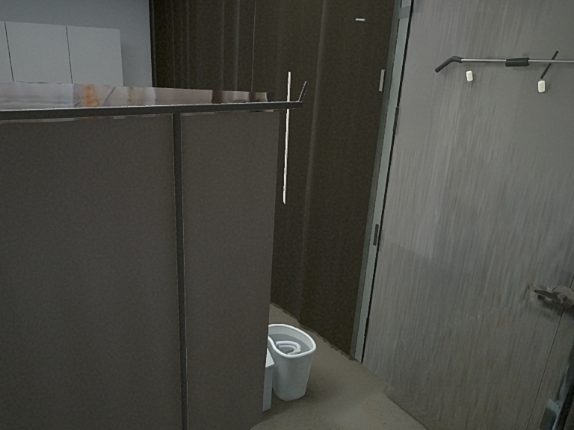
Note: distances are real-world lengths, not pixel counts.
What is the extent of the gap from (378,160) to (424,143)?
0.293 m

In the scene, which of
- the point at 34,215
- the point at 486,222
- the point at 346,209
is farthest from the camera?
the point at 346,209

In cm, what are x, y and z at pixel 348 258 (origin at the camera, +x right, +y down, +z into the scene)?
(36.6, 26.0, 272.4)

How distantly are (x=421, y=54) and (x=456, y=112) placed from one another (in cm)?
33.3

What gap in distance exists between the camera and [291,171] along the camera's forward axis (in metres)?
3.011

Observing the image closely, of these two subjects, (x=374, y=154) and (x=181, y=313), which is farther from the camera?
(x=374, y=154)

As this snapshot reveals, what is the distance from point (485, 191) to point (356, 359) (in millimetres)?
1416

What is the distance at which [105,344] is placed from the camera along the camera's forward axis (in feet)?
4.243

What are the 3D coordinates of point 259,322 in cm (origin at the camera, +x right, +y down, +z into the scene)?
(-9.9, 38.8, 165.9)

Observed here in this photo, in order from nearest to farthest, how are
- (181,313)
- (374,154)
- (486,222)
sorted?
(181,313) → (486,222) → (374,154)

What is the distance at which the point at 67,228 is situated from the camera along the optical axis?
113.0cm

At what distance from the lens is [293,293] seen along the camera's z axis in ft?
10.619

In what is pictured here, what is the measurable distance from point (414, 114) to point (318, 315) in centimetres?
146.8

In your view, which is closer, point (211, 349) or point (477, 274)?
point (211, 349)

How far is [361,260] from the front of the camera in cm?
265.0

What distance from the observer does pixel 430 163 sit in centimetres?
223.2

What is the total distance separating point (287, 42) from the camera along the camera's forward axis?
9.197ft

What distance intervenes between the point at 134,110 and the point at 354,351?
2235 mm

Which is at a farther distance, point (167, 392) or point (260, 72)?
point (260, 72)

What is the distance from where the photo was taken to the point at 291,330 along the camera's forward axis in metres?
2.645

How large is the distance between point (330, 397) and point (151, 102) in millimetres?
1990

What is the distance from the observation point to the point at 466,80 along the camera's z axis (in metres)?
2.014

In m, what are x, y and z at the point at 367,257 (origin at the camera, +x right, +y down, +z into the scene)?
(0.465, 0.249, 2.654)
